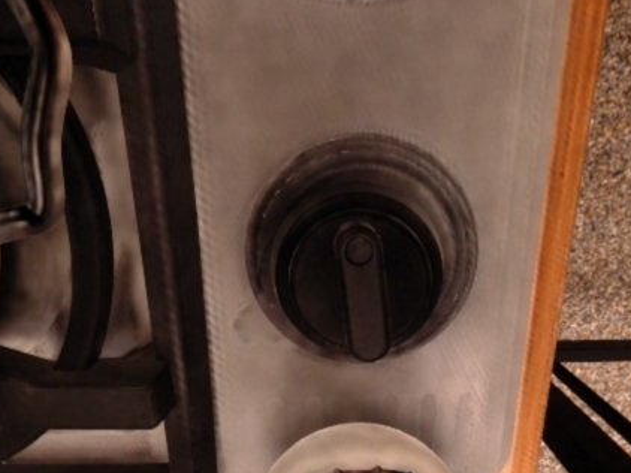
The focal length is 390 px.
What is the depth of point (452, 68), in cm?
7.5
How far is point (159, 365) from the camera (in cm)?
7.7
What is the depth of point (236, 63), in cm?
7.4
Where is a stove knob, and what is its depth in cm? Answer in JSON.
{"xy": [382, 273], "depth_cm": 6.2}
